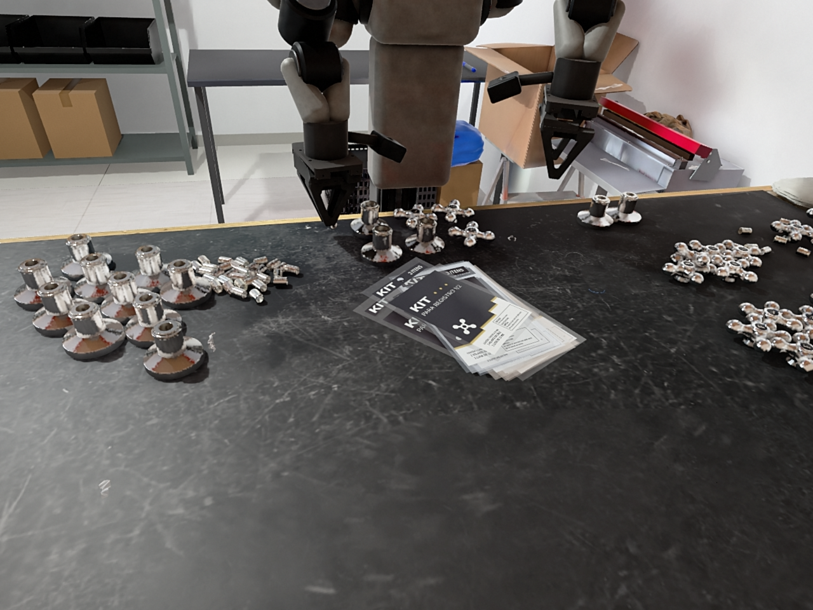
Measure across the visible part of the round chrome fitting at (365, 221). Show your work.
Actual size ≈ 5.1 cm
Opposite edges: (352, 233), (378, 211)
Size in pixels = √((378 - 352)² + (233 - 211)²) = 34 px
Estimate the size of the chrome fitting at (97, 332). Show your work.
Actual size ≈ 5.5 cm
Opposite edges: (72, 327), (125, 338)
Size in pixels = √((125 - 72)² + (338 - 327)²) = 54 px
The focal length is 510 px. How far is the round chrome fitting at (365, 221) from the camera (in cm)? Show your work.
Depth = focal length · actual size / size in pixels = 510 · 5.1 / 34 = 76.5 cm
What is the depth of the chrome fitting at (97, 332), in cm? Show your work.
Depth = focal length · actual size / size in pixels = 510 · 5.5 / 54 = 51.9 cm
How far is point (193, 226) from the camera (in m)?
0.742
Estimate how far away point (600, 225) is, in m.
0.799
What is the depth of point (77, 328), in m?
0.504
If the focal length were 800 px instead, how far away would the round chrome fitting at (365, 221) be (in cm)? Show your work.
Depth = focal length · actual size / size in pixels = 800 · 5.1 / 34 = 120.0 cm
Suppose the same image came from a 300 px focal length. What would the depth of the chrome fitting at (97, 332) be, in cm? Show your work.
Depth = focal length · actual size / size in pixels = 300 · 5.5 / 54 = 30.6 cm
